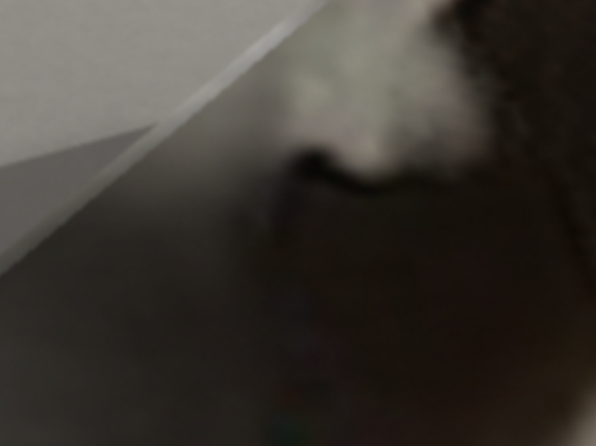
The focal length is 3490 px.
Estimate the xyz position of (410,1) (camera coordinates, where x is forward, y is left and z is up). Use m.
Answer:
(0.353, -0.011, 0.022)

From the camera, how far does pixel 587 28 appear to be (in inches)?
13.81

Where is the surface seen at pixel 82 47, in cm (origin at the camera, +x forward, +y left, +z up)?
(99.3, 6.1, 5.0)

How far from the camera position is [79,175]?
3.065ft

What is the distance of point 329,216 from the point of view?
1.063 feet

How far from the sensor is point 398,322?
312mm

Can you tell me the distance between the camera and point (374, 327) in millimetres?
312

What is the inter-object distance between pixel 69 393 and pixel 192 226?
2.6 centimetres

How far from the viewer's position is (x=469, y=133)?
33.6 centimetres

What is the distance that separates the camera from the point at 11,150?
3.126 ft

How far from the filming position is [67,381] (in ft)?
0.99

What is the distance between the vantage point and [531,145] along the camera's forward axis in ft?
1.10

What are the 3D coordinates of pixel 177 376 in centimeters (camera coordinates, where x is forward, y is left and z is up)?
(30.5, 1.0, -1.3)
